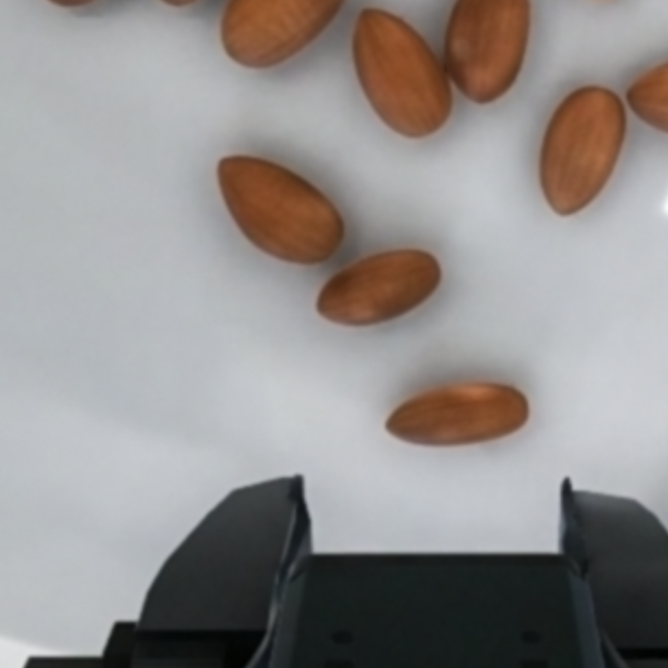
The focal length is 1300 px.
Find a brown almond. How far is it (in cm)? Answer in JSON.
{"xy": [461, 419], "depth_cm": 21.2}
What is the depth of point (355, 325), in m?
0.207
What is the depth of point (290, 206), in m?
0.197
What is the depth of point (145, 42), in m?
0.194
